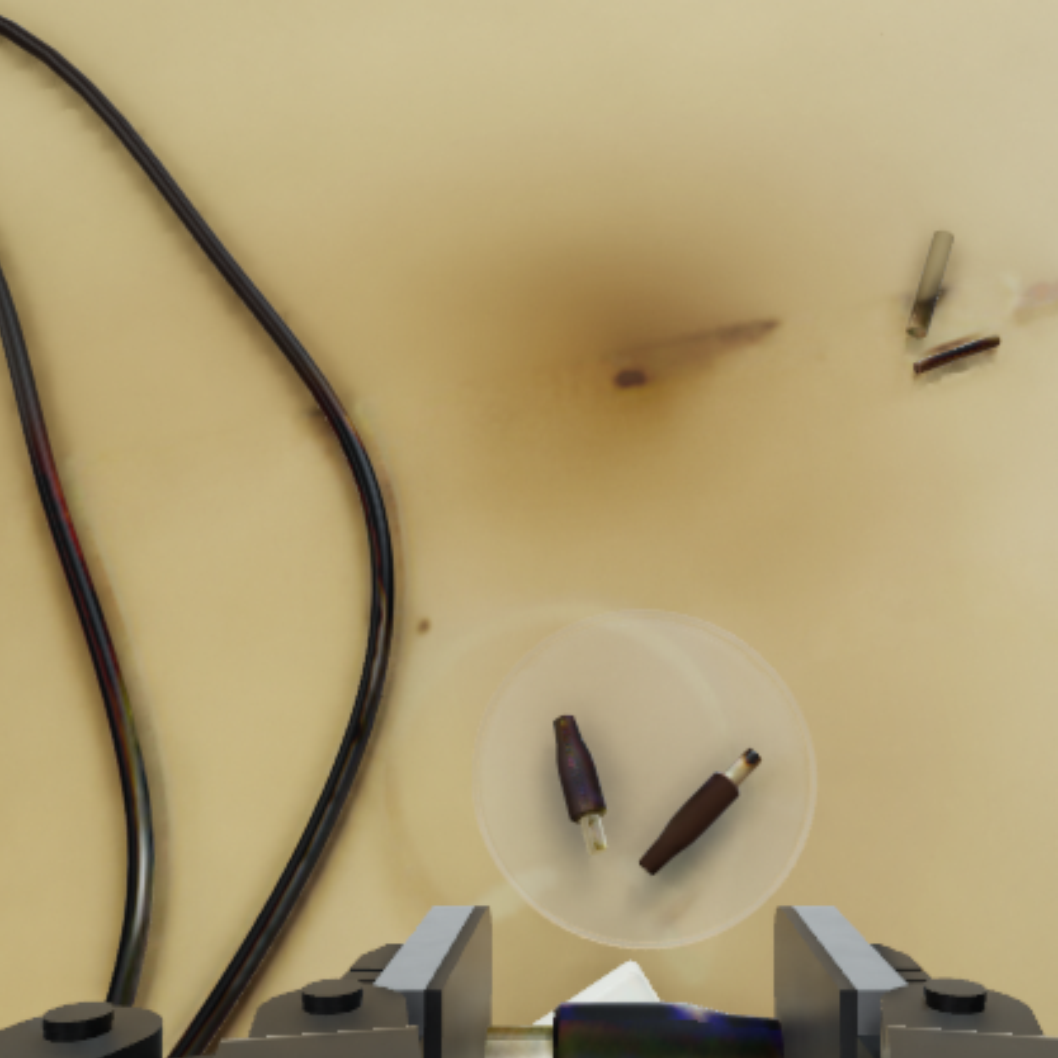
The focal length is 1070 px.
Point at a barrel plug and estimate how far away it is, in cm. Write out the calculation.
Position in the image: (597, 1044)
Edges: (485, 1049), (783, 1049)
Span in the image = 783 - 485 = 298 px
Actual span ≈ 3.5 cm
Depth = focal length * actual span / span in the image = 1070 * 3.5 / 298 = 12.6 cm
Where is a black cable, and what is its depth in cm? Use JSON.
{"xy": [135, 148], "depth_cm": 37.0}
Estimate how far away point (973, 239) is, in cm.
36.9
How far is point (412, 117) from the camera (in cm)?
38.7
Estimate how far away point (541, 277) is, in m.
0.360
